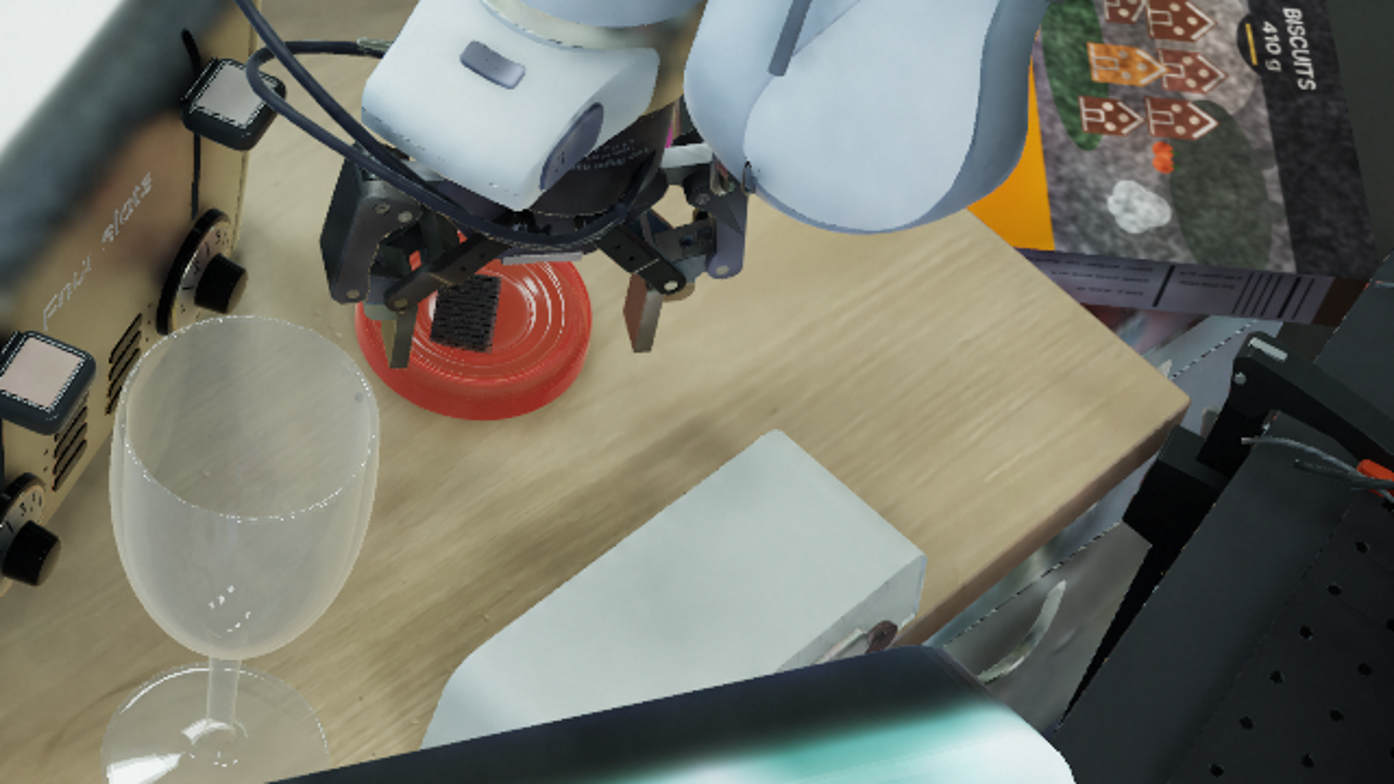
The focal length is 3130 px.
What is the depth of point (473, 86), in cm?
98.8
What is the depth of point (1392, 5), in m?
2.563
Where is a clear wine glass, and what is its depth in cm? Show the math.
Position in the image: (286, 523)
Edge pixels: (117, 547), (359, 555)
Size in pixels = sqrt((359 - 117)^2 + (555 - 547)^2) = 242 px
Physical size ≈ 7.4 cm
Distance from the camera = focal length * physical size / size in pixels = 3130 * 7.4 / 242 = 95.7 cm
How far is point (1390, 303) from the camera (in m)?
1.301
